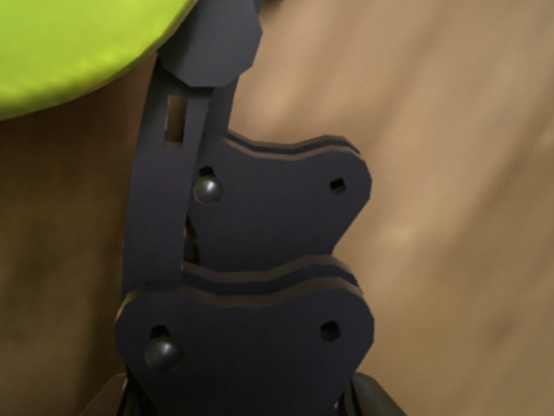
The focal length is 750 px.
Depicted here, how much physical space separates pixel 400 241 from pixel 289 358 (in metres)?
0.044

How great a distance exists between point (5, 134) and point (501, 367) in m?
0.091

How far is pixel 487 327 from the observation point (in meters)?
0.129

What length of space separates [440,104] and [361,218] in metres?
0.022

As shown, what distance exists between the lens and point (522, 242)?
124mm

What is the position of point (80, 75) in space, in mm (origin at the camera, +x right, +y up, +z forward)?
(-15, 10, 55)

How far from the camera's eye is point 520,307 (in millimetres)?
128

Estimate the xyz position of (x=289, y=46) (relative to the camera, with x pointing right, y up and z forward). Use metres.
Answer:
(0.002, 0.024, 0.113)

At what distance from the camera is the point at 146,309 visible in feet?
0.269

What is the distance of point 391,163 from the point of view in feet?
0.391

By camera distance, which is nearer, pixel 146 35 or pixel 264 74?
pixel 146 35

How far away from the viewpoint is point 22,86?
0.179ft

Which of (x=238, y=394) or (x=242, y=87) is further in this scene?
(x=242, y=87)

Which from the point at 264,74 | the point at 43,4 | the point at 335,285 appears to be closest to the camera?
the point at 43,4

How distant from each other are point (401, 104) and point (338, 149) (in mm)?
15

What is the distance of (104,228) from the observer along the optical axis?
12.1 cm

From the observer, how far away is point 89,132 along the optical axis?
116 millimetres
